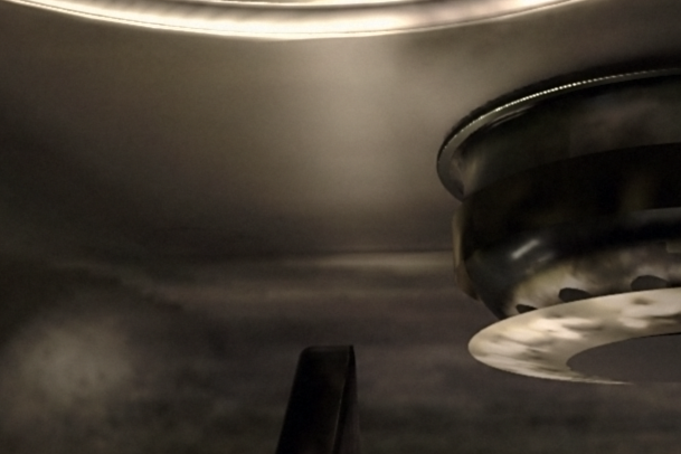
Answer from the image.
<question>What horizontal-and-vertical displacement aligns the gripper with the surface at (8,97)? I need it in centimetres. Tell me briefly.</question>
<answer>Jog 9.2 cm left and 3.7 cm up.</answer>
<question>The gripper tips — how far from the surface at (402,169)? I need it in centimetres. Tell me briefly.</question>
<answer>5.2 cm.</answer>
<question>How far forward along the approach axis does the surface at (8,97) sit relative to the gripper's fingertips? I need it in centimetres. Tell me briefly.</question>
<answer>Around 0.7 cm forward.</answer>
